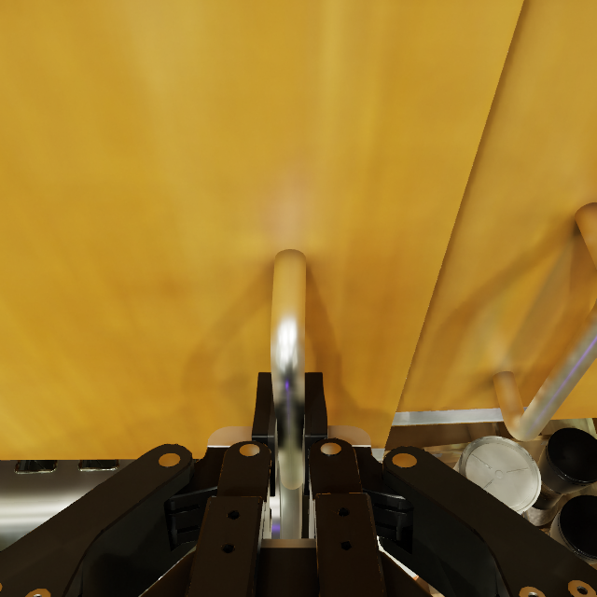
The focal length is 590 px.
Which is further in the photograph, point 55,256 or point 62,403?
point 62,403

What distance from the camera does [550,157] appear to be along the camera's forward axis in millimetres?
156

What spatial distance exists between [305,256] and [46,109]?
0.236 feet

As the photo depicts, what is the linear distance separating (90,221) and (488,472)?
50.5 cm

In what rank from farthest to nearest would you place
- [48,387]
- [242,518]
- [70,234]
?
[48,387]
[70,234]
[242,518]

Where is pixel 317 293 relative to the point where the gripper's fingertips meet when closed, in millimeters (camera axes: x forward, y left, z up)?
(-24, -8, 34)

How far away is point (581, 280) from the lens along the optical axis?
0.658ft

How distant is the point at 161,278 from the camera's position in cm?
16.8

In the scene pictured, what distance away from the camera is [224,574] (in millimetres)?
109

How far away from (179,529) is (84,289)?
2.85 inches

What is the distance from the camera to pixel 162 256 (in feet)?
0.526

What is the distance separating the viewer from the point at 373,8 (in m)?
0.106

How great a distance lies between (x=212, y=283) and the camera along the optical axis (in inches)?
6.70

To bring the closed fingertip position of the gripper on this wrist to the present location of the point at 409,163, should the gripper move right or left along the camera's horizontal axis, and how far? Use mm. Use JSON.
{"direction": "right", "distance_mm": 27}

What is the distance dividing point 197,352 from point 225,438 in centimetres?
4.4

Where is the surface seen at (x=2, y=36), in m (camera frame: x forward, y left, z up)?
(0.110, 0.055, 0.049)

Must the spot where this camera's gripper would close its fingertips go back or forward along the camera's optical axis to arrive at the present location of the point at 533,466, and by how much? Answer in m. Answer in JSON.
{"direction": "forward", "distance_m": 0.365}

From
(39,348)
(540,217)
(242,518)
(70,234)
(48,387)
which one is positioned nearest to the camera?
(242,518)

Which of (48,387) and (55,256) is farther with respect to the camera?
(48,387)

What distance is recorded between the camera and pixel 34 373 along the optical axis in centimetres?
21.2

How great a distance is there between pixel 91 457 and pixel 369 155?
210 millimetres

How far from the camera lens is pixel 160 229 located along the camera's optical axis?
15.2 cm

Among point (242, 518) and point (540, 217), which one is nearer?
point (242, 518)

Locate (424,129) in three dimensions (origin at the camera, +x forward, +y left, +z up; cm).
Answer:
(12.7, -2.7, 3.6)

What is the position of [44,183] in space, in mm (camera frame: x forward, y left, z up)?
(139, 60, 27)

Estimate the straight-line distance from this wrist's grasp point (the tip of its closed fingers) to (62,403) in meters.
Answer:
0.095

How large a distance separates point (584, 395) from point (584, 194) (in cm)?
13.8
